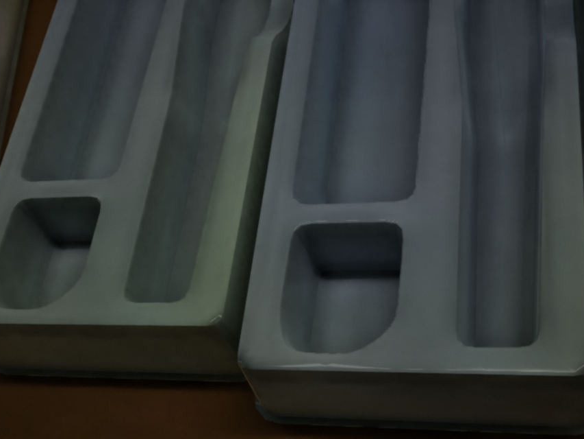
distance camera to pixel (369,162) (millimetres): 325
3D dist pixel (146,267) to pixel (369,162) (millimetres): 90
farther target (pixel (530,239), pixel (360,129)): pixel (360,129)
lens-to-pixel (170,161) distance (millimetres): 321
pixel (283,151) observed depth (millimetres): 297
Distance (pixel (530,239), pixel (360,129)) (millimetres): 82
